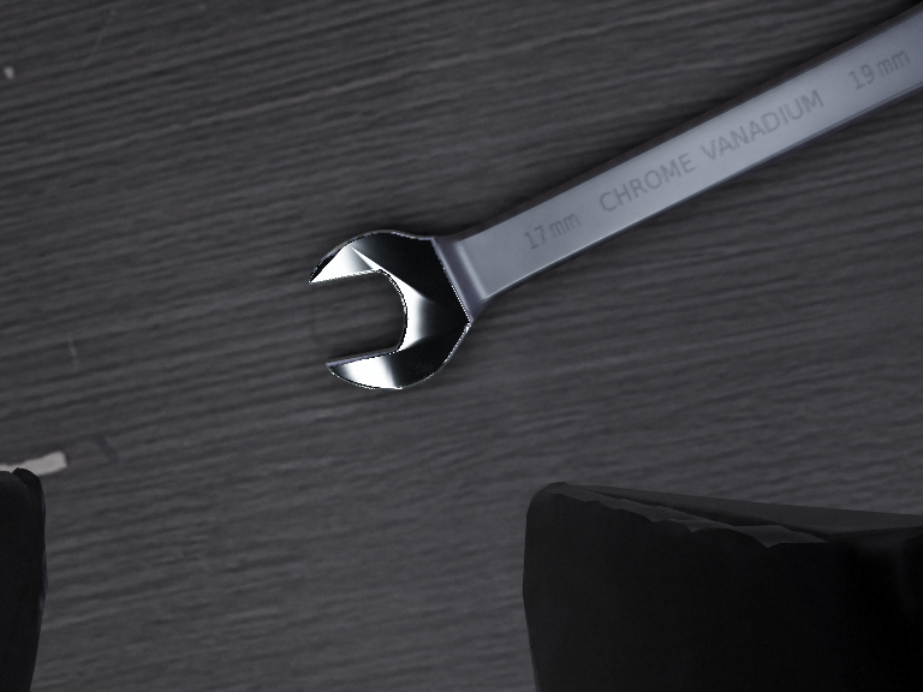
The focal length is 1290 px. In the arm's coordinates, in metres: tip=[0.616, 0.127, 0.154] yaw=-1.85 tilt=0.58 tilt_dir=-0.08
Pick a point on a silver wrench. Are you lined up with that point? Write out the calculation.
Silver wrench: at (751, 125)
Where the gripper would land: (430, 320)
Gap right in the image ≈ 0.065 m
Gap up in the image ≈ 0.041 m
Image right, in the arm's axes = (cos(yaw), sin(yaw)) = (cos(-1.85), sin(-1.85)) = (-0.276, -0.961)
Image up, in the arm's axes = (-sin(yaw), cos(yaw)) = (0.961, -0.276)
Move = gap right × image right + gap up × image up = 0.065 × (-0.276, -0.961) + 0.041 × (0.961, -0.276) = (0.021, -0.074) m
Target = tip + move = (0.616, 0.127) + (0.021, -0.074) = (0.637, 0.053) m
Distance to move = √(0.021² + (-0.074)²) = 0.077 m
Lined up (within 0.02 m)? 0.077 ≥ 0.02, so no
